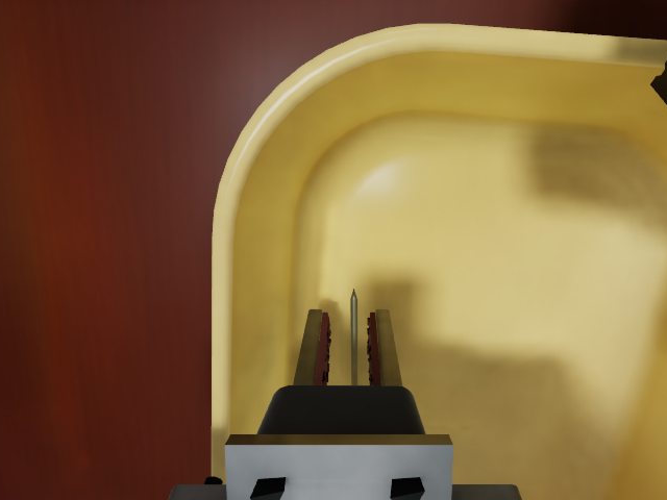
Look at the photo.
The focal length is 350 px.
How far off is the spot at pixel 285,355 from the grey nail seen at 353,342? Answer: 1.2 inches
How far is the grey nail seen at 353,342 from where the picture was taken? Answer: 6.0 inches
Please tell me the depth of the spot at pixel 461,418 as seen from the camera. Answer: 6.2 inches
How far off is the spot at pixel 656,356 from the spot at pixel 461,418? Answer: 3.2 inches
How far from the camera would you say the spot at pixel 595,245 is? Answer: 5.3 inches
Taking the spot at pixel 233,328 as the reference, how far behind it is the spot at pixel 285,355 in depth? Answer: 1.9 inches
What is the depth value of the spot at pixel 631,139? Answer: 4.6 inches
